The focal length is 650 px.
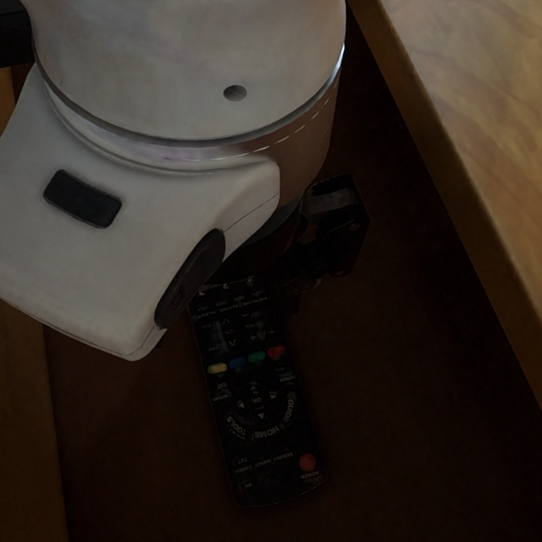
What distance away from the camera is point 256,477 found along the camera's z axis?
33.9 cm

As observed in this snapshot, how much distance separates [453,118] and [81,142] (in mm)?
112

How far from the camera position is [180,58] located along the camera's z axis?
0.144 meters

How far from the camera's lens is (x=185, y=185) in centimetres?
17.4

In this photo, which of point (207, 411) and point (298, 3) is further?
point (207, 411)

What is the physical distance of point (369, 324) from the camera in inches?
15.87

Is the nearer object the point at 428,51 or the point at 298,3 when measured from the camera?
the point at 298,3

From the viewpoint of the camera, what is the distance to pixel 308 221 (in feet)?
0.961

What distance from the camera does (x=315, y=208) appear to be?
295mm

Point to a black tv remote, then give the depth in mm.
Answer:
[282,463], 342 mm

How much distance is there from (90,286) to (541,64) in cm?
16.1

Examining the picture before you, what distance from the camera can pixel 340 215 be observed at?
0.295m

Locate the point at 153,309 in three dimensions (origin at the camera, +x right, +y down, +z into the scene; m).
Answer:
(-0.030, 0.010, 0.170)

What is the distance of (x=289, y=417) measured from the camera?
0.351 m

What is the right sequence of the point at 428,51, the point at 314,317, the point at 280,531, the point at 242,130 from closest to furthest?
the point at 242,130 < the point at 428,51 < the point at 280,531 < the point at 314,317

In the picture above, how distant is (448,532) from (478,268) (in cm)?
21.0

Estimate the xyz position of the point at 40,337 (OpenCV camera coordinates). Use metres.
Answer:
(-0.135, 0.039, 0.387)

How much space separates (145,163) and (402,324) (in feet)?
0.868
